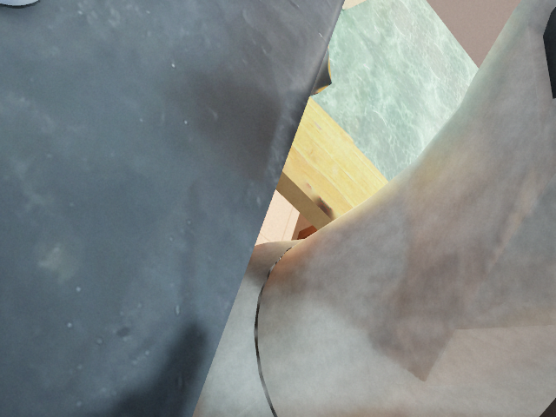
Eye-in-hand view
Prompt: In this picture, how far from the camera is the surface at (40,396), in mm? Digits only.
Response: 248

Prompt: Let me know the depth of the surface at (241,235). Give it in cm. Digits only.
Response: 36.4

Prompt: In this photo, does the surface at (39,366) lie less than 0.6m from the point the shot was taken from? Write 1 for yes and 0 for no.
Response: 1

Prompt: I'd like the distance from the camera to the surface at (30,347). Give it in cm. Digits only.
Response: 25.3

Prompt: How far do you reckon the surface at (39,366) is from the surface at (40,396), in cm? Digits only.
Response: 1.3

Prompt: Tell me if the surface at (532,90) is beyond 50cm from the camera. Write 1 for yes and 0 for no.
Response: 0

